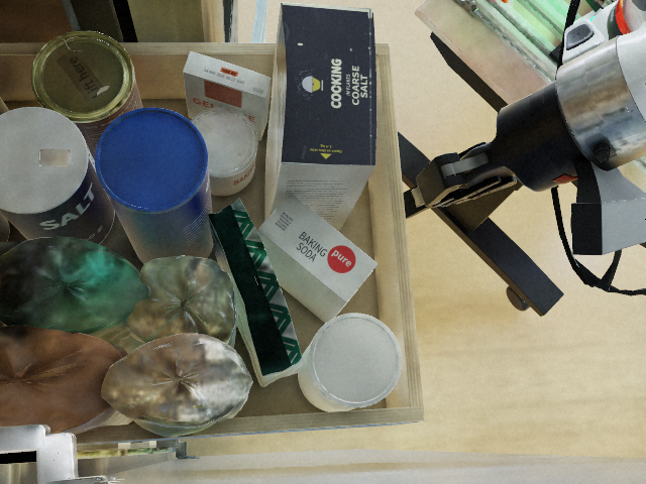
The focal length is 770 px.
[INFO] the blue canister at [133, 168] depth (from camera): 0.51 m
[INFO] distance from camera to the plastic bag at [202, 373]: 0.53 m
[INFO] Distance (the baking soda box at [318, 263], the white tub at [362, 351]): 0.07 m
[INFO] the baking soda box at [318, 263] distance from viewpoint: 0.59 m
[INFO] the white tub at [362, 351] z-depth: 0.58 m
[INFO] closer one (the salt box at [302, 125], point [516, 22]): the salt box at [302, 125]
